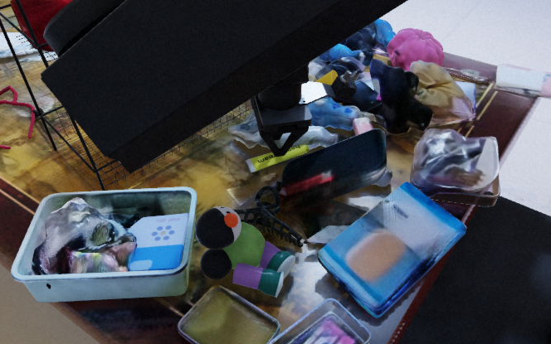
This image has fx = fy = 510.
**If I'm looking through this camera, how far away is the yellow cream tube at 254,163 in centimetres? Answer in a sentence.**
I'd estimate 75.6 cm.

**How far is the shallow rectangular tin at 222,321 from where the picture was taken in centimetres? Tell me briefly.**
Approximately 56.4 cm.

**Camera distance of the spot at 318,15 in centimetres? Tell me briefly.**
About 25.6 cm from the camera.

